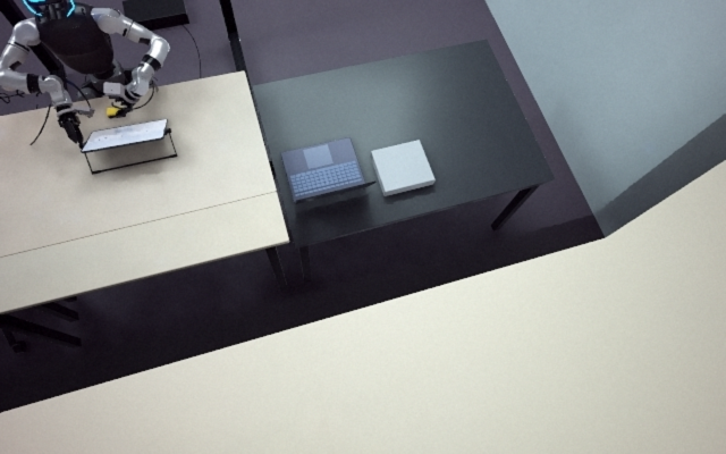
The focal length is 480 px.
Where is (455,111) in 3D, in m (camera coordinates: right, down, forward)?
(0.419, -0.522, 2.199)

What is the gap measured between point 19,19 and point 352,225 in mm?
1989

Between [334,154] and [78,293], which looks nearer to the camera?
[78,293]

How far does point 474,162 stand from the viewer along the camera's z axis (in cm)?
210.7

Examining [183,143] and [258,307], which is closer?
[183,143]

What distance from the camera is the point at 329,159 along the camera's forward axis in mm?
2042

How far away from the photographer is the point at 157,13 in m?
2.99

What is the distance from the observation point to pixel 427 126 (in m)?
2.16

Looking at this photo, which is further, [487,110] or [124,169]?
[487,110]

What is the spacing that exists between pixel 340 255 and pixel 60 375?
144.4 cm

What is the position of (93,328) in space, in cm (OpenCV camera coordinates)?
(-131.4, 49.5, 236.5)

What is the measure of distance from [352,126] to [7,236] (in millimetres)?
1366

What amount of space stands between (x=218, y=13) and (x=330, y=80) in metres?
1.41

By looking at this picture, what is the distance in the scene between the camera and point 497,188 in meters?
2.07

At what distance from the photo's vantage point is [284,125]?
210.9cm

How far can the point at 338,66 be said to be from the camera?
3049mm

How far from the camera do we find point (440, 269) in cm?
260.2
